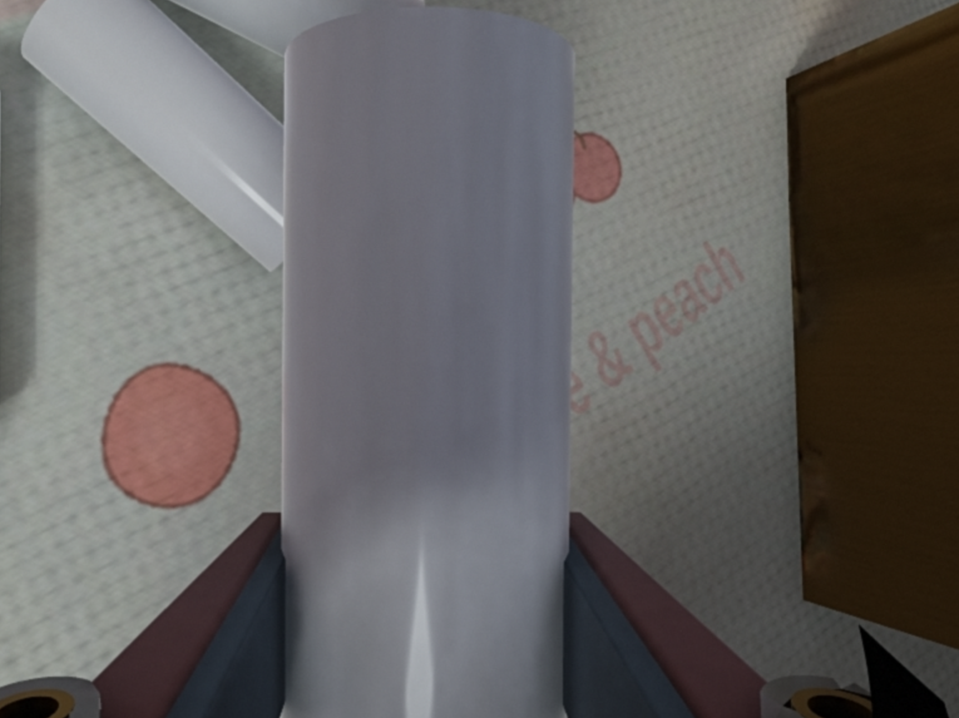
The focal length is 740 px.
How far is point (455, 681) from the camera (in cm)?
8.7
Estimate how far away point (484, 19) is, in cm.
8.6
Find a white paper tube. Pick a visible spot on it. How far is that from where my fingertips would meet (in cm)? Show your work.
Where the fingertips would meet: at (421, 579), depth: about 11.8 cm
White paper tube: at (404, 455), depth: about 8.6 cm
Forward = object depth - fingertip depth = 8.6 - 11.8 = -3.2 cm
Right of the fingertips: about -0.2 cm
Down from the fingertips: about -2.5 cm
Straight-line distance = sqrt(forward^2 + right^2 + down^2) = sqrt((-3.2)^2 + (-0.2)^2 + (-2.5)^2) = 4.1 cm
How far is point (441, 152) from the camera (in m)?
0.086
